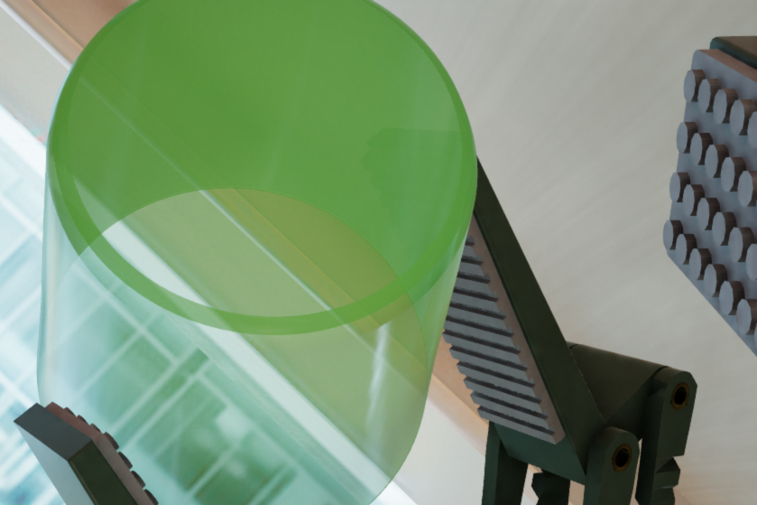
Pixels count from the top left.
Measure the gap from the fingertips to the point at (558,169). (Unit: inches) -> roughly 17.0 inches
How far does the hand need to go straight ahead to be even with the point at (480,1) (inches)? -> 14.4 inches or so.
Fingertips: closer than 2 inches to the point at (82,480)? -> No
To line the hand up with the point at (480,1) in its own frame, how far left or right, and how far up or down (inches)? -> It's 3.3 inches right and 1.6 inches down.
